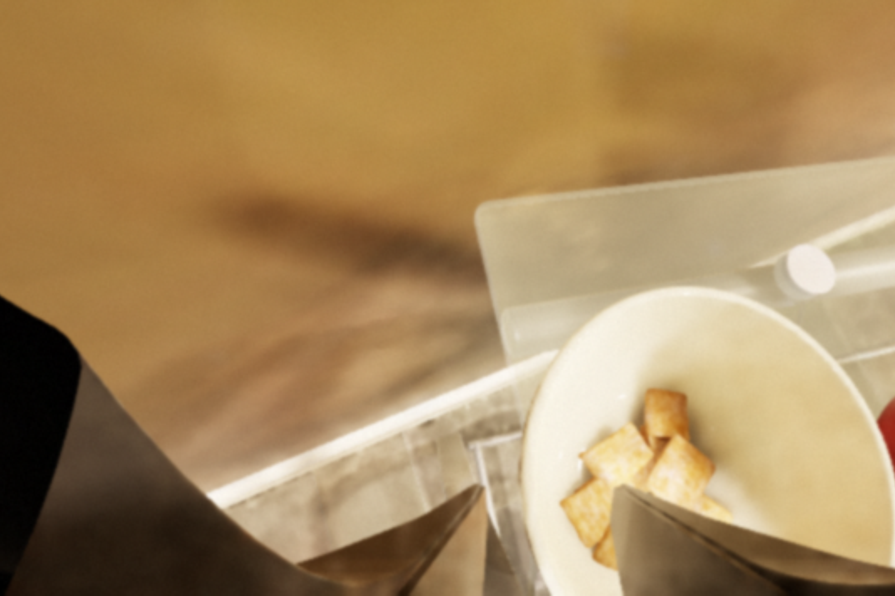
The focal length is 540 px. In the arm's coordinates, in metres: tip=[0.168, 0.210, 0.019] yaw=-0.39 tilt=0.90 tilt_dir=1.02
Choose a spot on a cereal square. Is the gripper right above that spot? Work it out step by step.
Cereal square: at (688, 466)
Spot straight below the gripper: (524, 500)
Gap right in the picture ≈ 0.070 m
Gap up in the picture ≈ 0.011 m
Picture right, in the arm's axes = (cos(yaw), sin(yaw)) = (cos(-0.39), sin(-0.39)) = (0.925, -0.380)
Picture up, in the arm's axes = (-sin(yaw), cos(yaw)) = (0.380, 0.925)
Move = gap right × picture right + gap up × picture up = 0.070 × (0.925, -0.380) + 0.011 × (0.380, 0.925) = (0.069, -0.016) m
Goal = tip + move = (0.168, 0.210) + (0.069, -0.016) = (0.237, 0.194) m
Length of the move = √(0.069² + (-0.016)²) = 0.071 m
Lined up (within 0.02 m)? 0.071 ≥ 0.02, so no
